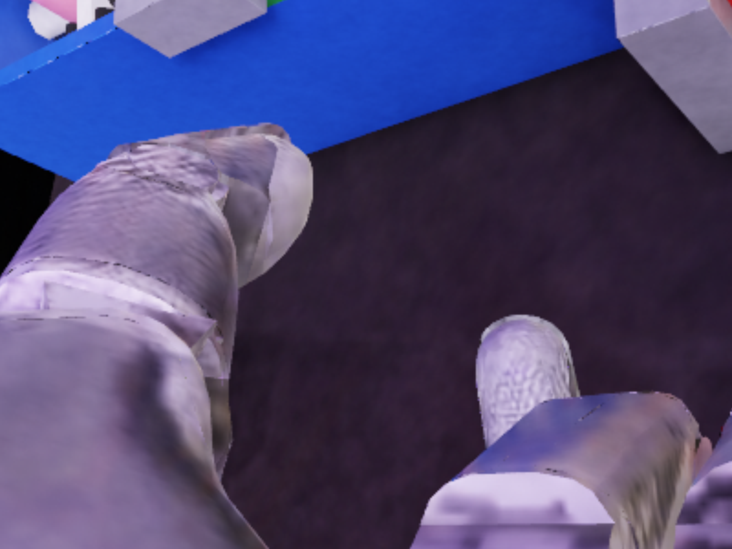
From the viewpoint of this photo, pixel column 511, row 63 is 39 centimeters away.
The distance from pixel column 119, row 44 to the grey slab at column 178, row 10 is 4 centimeters.
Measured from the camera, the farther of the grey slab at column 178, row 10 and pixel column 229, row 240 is the grey slab at column 178, row 10.
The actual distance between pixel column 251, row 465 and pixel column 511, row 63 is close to 19 centimeters.
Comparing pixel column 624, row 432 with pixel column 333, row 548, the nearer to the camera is pixel column 624, row 432.
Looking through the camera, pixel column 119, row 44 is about 37 centimeters away.
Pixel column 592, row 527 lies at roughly 7 centimeters from the camera.
